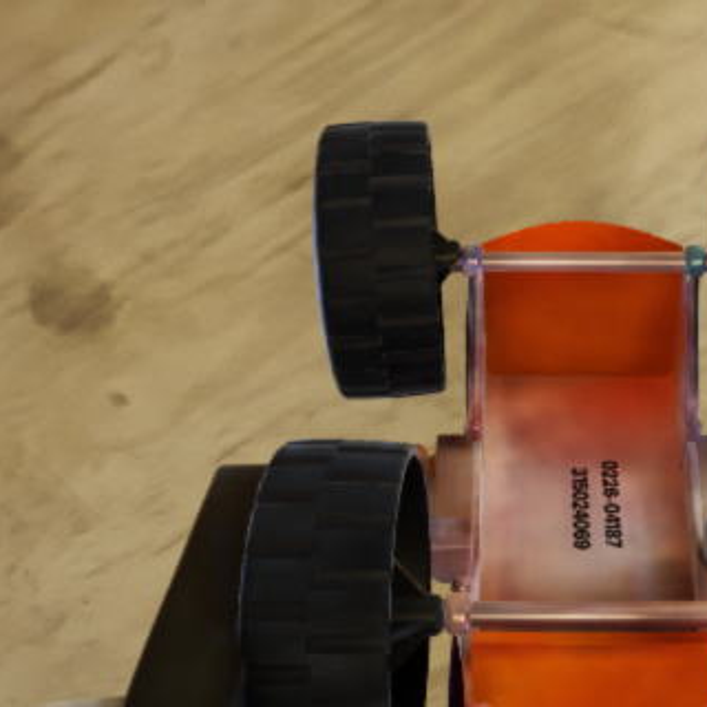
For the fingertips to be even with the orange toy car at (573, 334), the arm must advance 2.6 centimetres.
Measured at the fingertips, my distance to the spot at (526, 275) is 2.9 centimetres.
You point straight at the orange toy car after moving 0.1 centimetres left and 0.7 centimetres up.
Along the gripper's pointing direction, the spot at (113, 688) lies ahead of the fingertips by 8.8 centimetres.
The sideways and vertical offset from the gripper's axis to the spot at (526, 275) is 0.6 centimetres left and 1.5 centimetres up.
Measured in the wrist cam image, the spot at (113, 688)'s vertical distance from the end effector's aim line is 10.1 centimetres down.
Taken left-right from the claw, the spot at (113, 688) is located 8.4 centimetres left.
